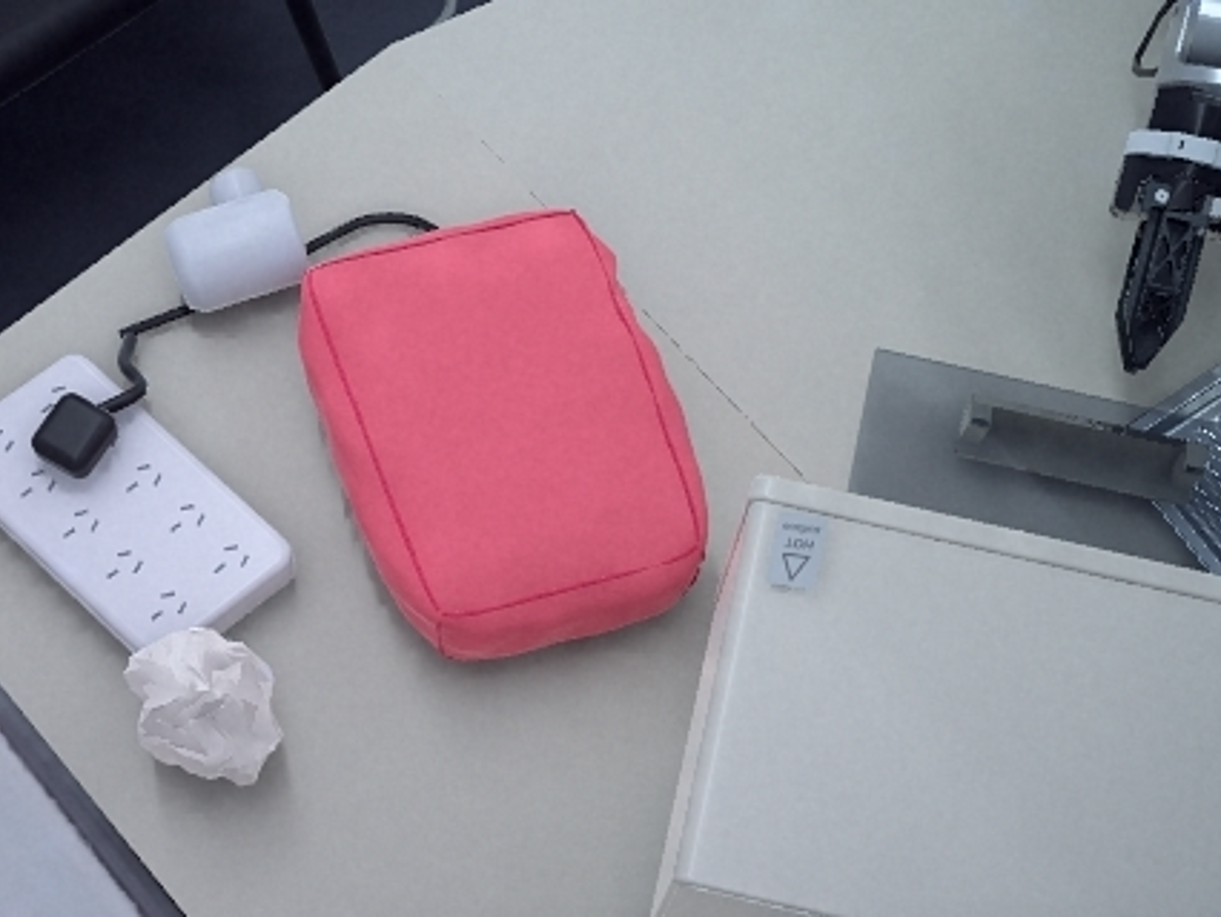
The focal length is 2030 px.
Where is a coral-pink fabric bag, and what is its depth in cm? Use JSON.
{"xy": [419, 391], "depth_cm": 98.3}
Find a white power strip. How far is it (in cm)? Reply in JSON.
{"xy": [73, 459], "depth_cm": 99.2}
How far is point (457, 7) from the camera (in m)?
2.048
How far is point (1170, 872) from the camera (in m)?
0.811
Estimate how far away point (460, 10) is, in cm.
204.7
